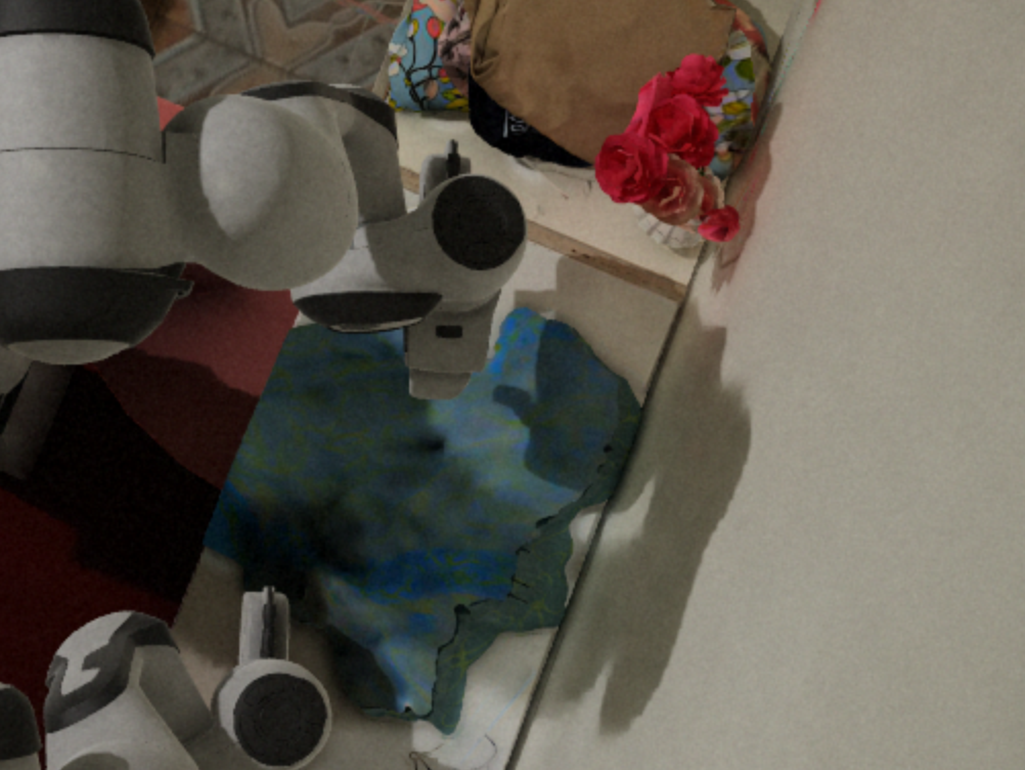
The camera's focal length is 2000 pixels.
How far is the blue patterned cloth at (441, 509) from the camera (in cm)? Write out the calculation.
True size ≈ 31.5 cm
Endpoints: (245, 430), (568, 560)
Size in the image = √((568 - 245)² + (560 - 430)²) = 348 px
Depth = focal length × true size / size in the image = 2000 × 31.5 / 348 = 181.0 cm
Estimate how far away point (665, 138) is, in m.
1.68
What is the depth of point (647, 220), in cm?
182.6
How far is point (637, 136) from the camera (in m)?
1.65
